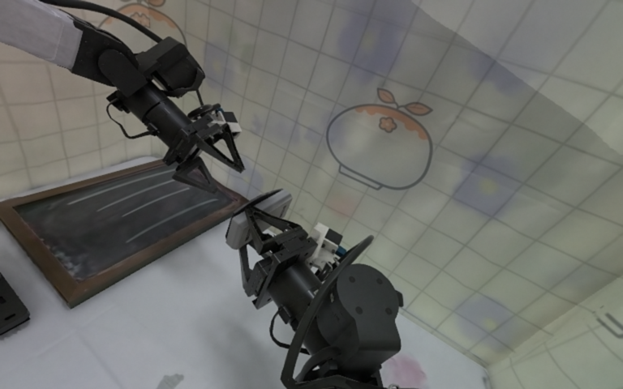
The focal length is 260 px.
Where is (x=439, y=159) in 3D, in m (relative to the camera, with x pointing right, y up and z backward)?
(0.224, 0.062, -0.451)

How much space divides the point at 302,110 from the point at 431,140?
25.8 cm

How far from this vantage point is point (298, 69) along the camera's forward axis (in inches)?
20.00

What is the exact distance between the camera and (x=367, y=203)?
530 millimetres

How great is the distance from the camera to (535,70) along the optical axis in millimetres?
347

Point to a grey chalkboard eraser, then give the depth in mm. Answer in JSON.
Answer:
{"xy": [274, 203], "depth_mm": 372}

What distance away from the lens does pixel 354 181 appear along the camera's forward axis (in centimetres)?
52.4

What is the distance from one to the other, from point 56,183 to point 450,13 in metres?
0.850

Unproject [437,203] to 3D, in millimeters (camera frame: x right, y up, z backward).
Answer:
(231, -16, -471)

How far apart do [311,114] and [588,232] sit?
482 millimetres

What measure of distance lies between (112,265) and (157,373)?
212mm

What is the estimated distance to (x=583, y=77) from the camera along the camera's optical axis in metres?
0.326

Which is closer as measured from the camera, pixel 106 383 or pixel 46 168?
pixel 106 383

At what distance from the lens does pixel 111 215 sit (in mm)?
548

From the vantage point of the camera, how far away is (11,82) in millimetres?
437

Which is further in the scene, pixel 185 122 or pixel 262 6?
pixel 262 6

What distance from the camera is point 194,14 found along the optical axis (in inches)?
22.46

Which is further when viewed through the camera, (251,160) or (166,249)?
(251,160)
